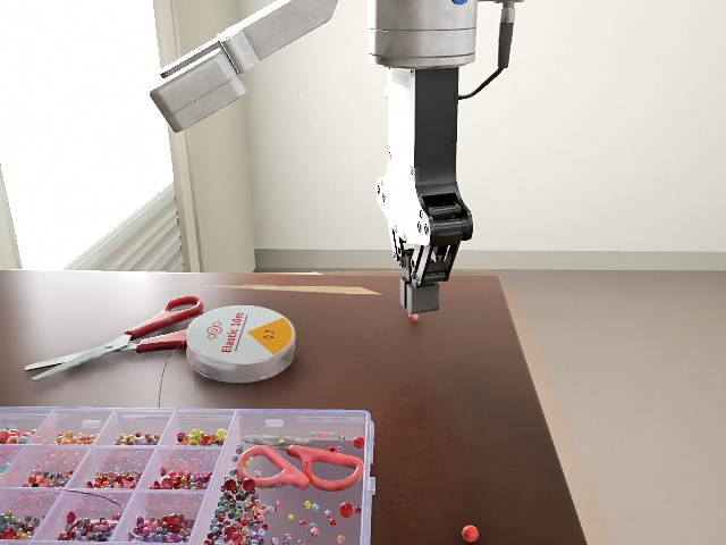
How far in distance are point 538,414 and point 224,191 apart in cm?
191.3

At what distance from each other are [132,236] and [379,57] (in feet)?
4.368

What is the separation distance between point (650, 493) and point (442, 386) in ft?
4.084

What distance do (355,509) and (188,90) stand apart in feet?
0.683

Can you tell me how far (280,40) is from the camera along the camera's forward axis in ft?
1.122

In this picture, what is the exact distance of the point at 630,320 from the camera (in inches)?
85.92

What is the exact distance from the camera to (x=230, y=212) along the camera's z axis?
7.452 feet

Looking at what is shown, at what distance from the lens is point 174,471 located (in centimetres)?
32.9

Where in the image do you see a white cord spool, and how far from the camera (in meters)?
(241, 337), 0.427 meters

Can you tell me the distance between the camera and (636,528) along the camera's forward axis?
136.1 cm

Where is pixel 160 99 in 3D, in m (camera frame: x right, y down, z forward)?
(-0.096, -0.082, 0.333)

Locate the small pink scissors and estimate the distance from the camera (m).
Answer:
(304, 446), 0.345 m

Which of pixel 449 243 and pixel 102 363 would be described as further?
pixel 102 363

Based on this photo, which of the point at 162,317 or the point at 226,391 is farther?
the point at 162,317

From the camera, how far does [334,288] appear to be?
537 mm

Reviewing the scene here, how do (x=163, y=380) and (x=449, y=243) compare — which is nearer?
(x=449, y=243)

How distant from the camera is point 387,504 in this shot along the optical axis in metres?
0.316

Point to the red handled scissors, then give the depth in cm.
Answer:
(171, 343), 44.7 cm

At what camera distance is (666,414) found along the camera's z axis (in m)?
1.711

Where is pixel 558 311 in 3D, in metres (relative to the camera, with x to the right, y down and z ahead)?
(0.627, 0.125, 2.248)
